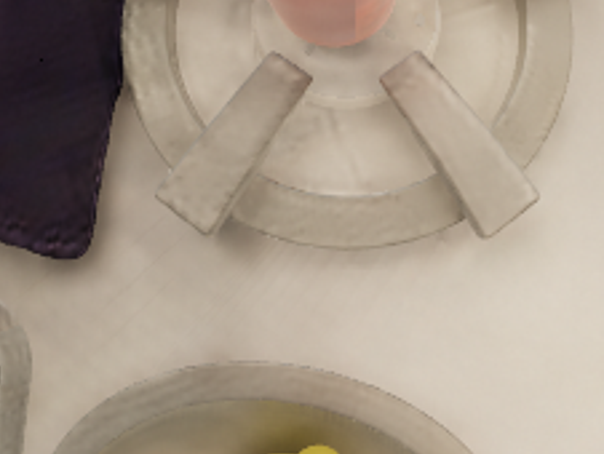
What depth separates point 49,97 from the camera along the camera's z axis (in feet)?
0.54

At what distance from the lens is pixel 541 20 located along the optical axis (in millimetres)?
149

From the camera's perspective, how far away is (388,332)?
0.16 meters

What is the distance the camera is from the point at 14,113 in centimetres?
16.6

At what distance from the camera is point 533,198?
137 mm

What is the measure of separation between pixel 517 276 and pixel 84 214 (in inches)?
4.90

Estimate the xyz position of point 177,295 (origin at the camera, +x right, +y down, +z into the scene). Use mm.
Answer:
(-36, 20, 170)

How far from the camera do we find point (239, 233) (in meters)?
0.17

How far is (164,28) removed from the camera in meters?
0.16

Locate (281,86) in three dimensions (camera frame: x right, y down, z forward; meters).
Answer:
(-0.005, -0.035, 0.145)

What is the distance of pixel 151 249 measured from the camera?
170 millimetres

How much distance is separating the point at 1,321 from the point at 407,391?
0.12 meters

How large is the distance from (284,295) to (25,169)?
0.283 feet

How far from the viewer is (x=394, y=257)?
0.536 ft

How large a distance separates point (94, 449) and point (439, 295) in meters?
0.12

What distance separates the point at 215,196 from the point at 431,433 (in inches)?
3.56

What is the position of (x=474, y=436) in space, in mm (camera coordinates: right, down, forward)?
(50, 61, 162)
